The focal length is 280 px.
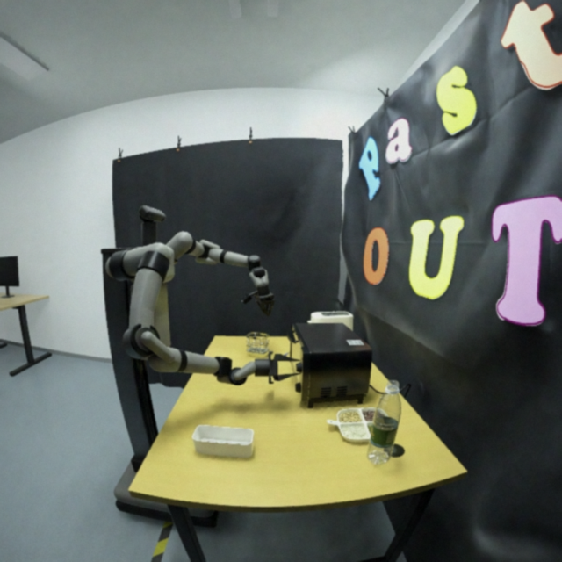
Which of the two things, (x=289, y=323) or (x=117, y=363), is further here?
(x=289, y=323)

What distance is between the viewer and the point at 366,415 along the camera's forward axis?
781 mm

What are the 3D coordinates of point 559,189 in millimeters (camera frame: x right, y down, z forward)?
(579, -191, 357)

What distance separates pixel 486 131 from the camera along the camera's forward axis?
0.585 metres

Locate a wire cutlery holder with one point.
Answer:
(264, 352)

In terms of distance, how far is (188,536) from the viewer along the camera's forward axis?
52.2cm

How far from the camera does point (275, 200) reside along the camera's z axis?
193.8 cm

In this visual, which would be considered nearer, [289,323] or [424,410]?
[424,410]

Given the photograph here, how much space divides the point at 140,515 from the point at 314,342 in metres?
1.140

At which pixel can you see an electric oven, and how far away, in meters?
(324, 371), 0.849 meters

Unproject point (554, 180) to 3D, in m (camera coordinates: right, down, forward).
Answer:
(0.578, -0.213, 0.367)

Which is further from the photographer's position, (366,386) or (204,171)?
(204,171)

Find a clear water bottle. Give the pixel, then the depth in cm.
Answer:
[378, 447], 56.4 cm

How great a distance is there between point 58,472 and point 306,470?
1535 mm

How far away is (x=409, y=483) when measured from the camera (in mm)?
486

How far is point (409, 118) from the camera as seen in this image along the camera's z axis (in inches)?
40.14

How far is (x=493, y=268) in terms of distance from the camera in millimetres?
595

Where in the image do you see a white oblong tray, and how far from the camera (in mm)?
(223, 441), 673 mm

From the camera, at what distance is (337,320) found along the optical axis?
145.8 centimetres

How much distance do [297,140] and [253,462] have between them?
1.886 metres

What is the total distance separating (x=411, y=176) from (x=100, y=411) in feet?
8.271
